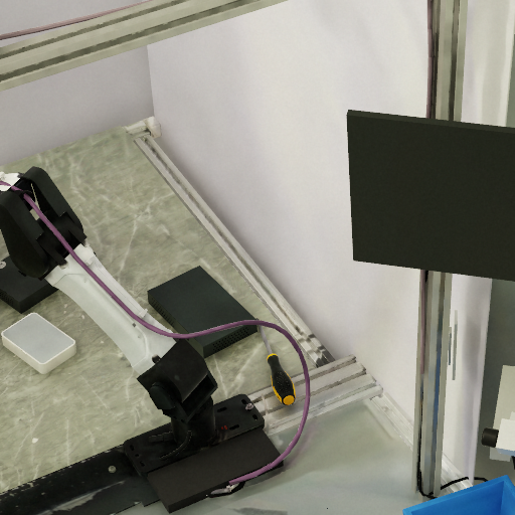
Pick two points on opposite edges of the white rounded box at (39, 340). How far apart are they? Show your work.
Real size ≈ 7.4 cm
Edge pixels: (25, 361), (52, 324)
Apparent size = sqrt((52 - 25)^2 + (361 - 324)^2) = 46 px
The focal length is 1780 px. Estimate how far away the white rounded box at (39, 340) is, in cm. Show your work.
Distance from the camera = focal length * real size / apparent size = 1780 * 7.4 / 46 = 286.3 cm
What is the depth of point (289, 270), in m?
2.831
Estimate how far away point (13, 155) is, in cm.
310.7
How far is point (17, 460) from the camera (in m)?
2.570
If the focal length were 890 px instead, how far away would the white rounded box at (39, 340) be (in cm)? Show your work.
Distance from the camera = focal length * real size / apparent size = 890 * 7.4 / 46 = 143.2 cm
